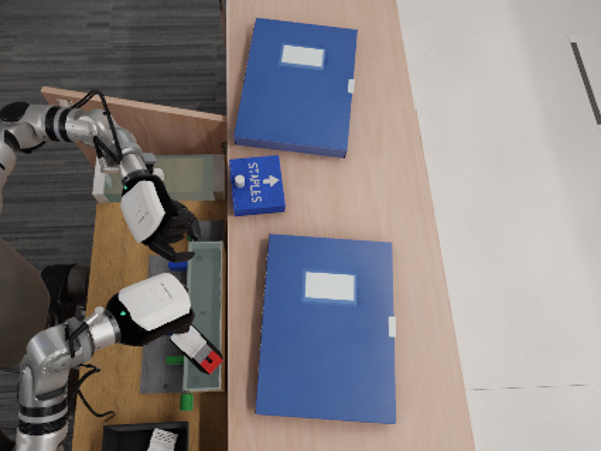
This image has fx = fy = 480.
As far as I can tell, the cartridge at pixel (195,345) is 84.5 cm from the camera.
Relative to the camera, the blue folder at pixel (289,86) sits at a depth of 102.5 cm.
Measured from the camera, the closer of the spot at pixel (572,68) and the spot at pixel (123,43) is the spot at pixel (572,68).
The camera sees the spot at pixel (272,72) at a depth of 103.6 cm.
The spot at pixel (372,50) appears at a camera distance of 112.1 cm.
The Euclidean distance from the spot at pixel (535,293) to the spot at pixel (572,68) measures 65.2 cm.
